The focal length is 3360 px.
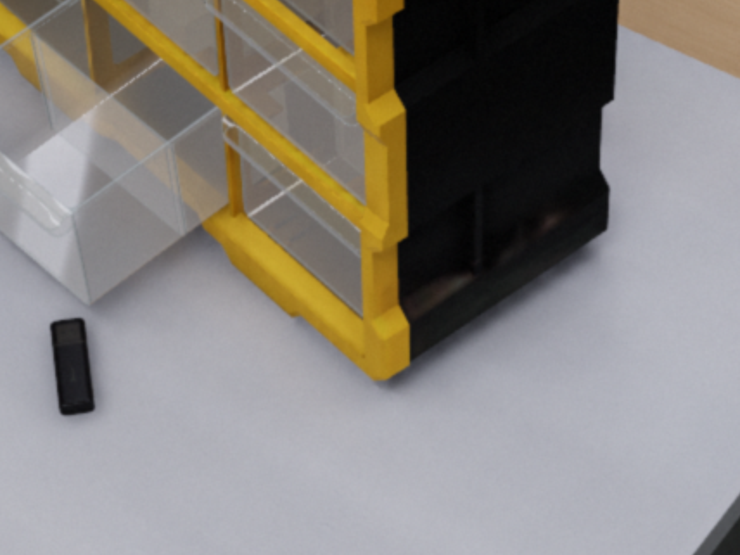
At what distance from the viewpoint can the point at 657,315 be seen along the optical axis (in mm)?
1755

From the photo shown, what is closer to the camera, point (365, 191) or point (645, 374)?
point (365, 191)

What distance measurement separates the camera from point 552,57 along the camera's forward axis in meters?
1.635

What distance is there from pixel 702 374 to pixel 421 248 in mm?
169

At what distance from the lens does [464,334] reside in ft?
5.740

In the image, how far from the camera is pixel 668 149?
6.017 feet

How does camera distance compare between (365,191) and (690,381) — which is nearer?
(365,191)

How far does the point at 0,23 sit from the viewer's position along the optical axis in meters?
1.876

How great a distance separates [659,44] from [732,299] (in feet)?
0.635

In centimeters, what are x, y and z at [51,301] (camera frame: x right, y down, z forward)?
(-16.8, 1.3, 177.1)

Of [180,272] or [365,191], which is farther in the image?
[180,272]

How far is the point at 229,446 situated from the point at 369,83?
0.240m

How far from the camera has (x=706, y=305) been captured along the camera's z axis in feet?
5.771

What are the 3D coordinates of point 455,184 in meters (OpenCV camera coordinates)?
(0.042, -0.046, 1.643)

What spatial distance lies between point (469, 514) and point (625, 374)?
4.75 inches

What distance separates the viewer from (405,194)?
1616 millimetres

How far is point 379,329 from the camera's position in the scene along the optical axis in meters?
1.682
